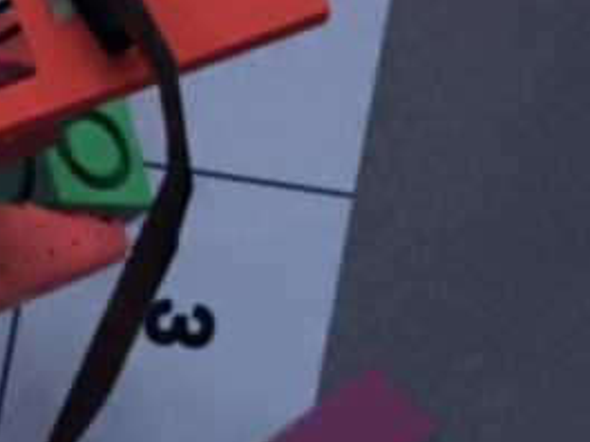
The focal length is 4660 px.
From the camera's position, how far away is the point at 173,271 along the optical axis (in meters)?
0.845

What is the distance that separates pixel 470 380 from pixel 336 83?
62 mm

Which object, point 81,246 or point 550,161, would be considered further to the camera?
point 550,161

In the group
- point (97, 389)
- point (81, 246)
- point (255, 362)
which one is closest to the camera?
point (97, 389)

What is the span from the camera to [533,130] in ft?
2.806

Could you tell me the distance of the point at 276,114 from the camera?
2.806 ft

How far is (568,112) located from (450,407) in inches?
2.41

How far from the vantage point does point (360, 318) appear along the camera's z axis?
33.18 inches

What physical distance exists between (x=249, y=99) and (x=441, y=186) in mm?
39

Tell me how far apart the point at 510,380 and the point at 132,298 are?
17.5 centimetres

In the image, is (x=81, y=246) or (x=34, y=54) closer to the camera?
(x=34, y=54)

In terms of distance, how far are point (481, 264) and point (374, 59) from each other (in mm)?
44

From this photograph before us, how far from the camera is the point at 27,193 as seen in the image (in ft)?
2.623

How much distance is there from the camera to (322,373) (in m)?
0.839

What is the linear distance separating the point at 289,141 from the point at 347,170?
0.012 metres

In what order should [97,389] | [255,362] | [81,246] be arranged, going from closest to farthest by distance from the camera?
[97,389], [81,246], [255,362]

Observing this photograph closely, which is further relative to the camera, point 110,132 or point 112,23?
point 110,132

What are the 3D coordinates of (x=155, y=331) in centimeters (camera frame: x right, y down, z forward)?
(-2.5, 2.0, 84.1)

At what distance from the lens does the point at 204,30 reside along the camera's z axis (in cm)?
71.2

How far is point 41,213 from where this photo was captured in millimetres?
777

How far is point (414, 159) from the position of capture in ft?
2.799

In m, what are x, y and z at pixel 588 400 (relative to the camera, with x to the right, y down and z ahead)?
(0.053, 0.032, 0.838)

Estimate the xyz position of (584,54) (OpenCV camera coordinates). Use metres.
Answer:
(0.053, -0.031, 0.861)
